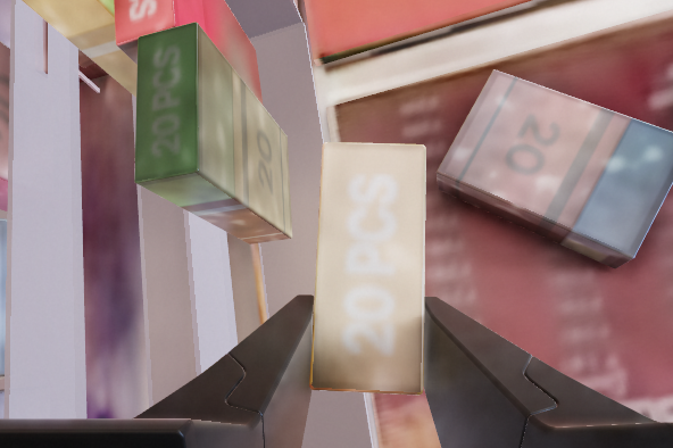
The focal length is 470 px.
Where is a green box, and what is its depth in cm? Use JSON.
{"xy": [234, 151], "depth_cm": 17.2}
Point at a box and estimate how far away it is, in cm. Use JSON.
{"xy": [376, 290], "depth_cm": 9.9}
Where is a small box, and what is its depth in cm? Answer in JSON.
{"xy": [566, 181], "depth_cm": 19.2}
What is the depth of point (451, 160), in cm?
20.5
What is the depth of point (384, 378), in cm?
9.5
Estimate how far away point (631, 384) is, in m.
0.193
